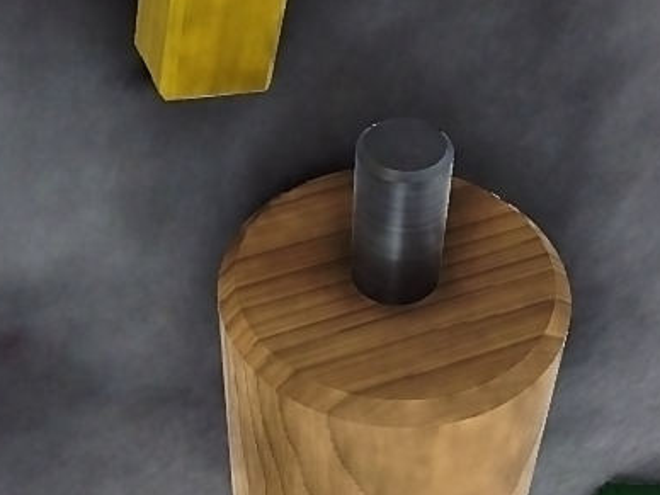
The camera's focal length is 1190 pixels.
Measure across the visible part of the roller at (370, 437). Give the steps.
Real size ≈ 3.7 cm
Opposite edges: (227, 437), (540, 437)
Apparent size = 540 − 227 = 313 px
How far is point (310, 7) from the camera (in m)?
0.13
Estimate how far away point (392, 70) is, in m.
0.14
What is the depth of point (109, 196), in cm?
13.6
